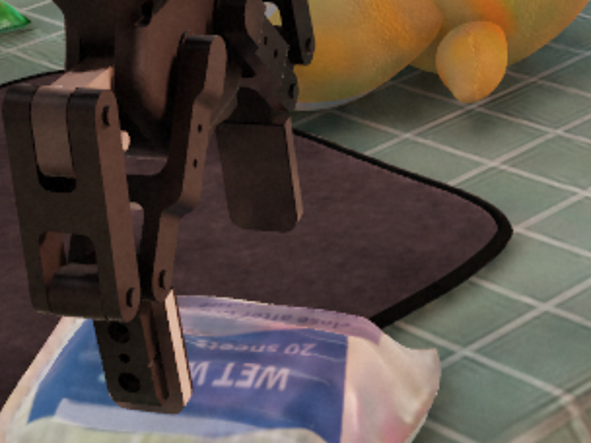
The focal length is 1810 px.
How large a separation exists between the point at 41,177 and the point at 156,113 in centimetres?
3.8

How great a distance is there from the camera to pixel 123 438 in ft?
1.725

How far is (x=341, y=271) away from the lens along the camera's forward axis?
2.092 feet

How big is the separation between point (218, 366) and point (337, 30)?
0.241m

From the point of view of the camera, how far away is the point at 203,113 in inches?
18.19

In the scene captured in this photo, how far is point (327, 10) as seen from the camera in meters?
0.738

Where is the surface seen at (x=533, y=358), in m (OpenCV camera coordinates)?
(0.076, 0.044, 0.580)

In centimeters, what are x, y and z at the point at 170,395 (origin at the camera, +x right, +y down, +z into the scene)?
(-3.3, 4.6, 48.0)

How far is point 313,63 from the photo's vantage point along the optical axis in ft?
2.437

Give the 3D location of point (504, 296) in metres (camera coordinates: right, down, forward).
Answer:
(0.072, 0.026, 0.620)

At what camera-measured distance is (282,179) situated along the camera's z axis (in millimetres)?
546

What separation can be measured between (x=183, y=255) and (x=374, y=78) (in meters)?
0.142

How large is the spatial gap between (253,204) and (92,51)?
0.121m

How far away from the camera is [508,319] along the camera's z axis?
60.5 cm

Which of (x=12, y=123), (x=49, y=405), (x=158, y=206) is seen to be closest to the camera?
(x=12, y=123)

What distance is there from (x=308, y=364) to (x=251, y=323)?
0.090 ft

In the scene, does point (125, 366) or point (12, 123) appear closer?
point (12, 123)

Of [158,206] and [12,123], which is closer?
[12,123]

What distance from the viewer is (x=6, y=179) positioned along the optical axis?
74.0 cm

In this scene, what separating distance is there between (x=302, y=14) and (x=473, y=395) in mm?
129

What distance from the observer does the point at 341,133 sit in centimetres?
76.6

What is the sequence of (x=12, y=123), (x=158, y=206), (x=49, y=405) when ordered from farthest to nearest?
(x=49, y=405) > (x=158, y=206) > (x=12, y=123)

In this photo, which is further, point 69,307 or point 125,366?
point 125,366
